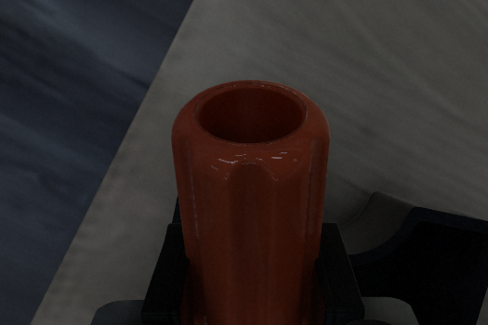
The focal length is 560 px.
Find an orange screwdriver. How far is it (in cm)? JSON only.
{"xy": [257, 153], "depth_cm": 9.2}
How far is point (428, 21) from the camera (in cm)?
20.6
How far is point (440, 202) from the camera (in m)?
0.22
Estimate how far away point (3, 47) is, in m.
1.04
